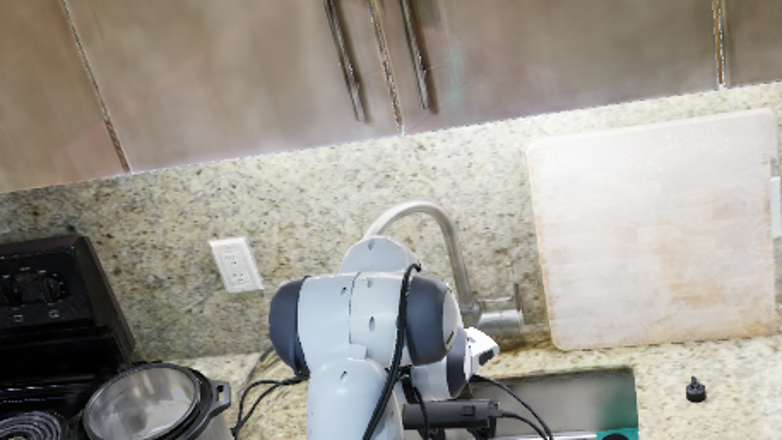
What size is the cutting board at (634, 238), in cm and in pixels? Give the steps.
Actual span ≈ 36.9 cm
Edges: (539, 252), (781, 219)
Span in the image = √((781 - 539)² + (252 - 219)²) = 244 px
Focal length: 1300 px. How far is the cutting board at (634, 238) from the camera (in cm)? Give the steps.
Depth = focal length × actual span / span in the image = 1300 × 36.9 / 244 = 196.6 cm
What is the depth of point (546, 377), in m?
2.208
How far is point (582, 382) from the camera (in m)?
2.206
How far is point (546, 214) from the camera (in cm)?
210.4
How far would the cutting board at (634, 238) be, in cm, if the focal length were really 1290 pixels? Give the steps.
Depth = focal length × actual span / span in the image = 1290 × 36.9 / 244 = 195.1 cm
